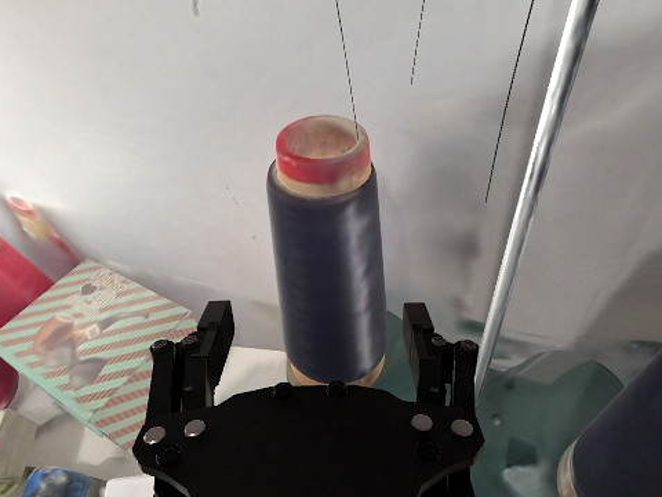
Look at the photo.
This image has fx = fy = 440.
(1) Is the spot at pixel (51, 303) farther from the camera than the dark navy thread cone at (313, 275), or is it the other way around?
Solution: the spot at pixel (51, 303)
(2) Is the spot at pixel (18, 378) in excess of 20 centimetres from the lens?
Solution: yes
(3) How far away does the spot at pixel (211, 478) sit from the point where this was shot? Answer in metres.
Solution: ~0.105 metres
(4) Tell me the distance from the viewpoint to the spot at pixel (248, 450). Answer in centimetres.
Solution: ~11.2 centimetres
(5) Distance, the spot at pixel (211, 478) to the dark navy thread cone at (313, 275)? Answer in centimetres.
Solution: ~11.3 centimetres
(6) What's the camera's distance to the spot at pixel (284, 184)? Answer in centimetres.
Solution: ~18.9 centimetres
